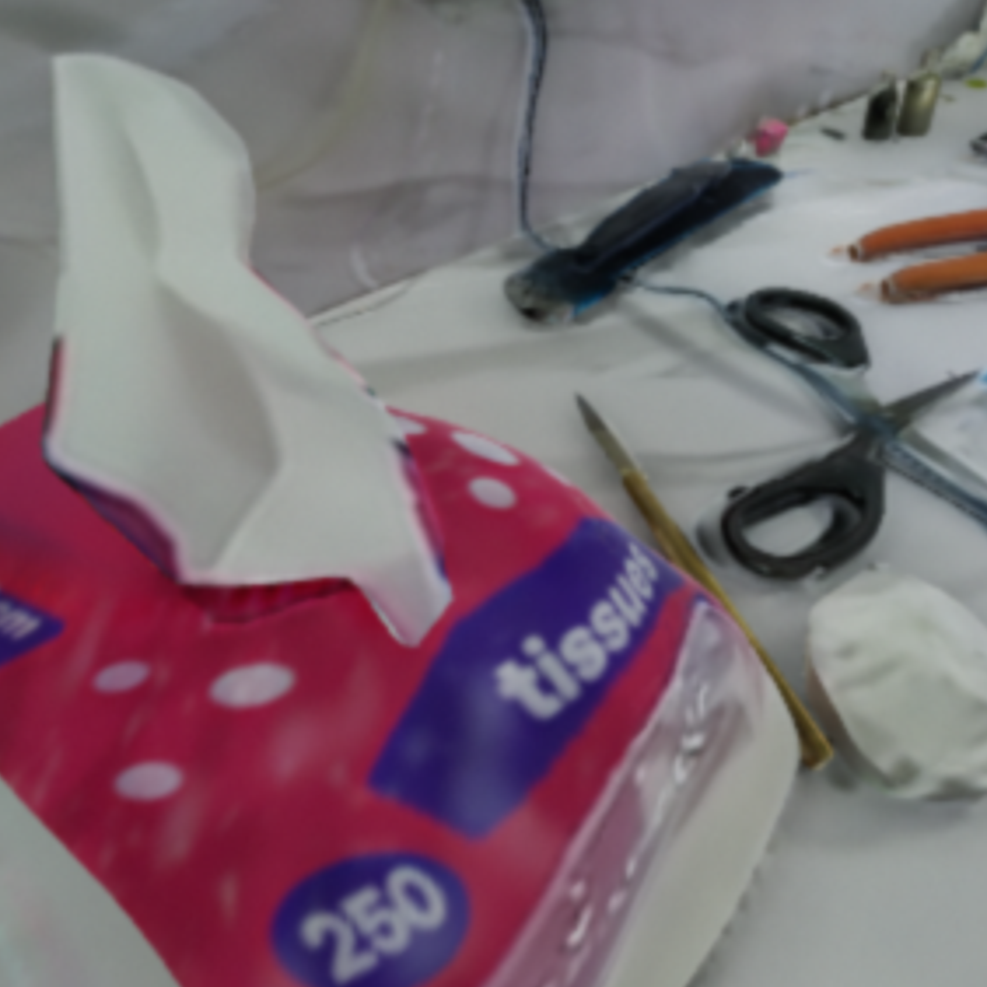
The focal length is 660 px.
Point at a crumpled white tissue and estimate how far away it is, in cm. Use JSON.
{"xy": [873, 663], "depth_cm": 14.5}
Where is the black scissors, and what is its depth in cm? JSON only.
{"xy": [831, 474], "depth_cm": 20.0}
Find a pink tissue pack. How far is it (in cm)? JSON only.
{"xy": [481, 747], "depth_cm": 8.4}
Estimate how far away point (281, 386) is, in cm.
10.6
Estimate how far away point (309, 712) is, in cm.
9.3
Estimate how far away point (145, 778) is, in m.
0.100
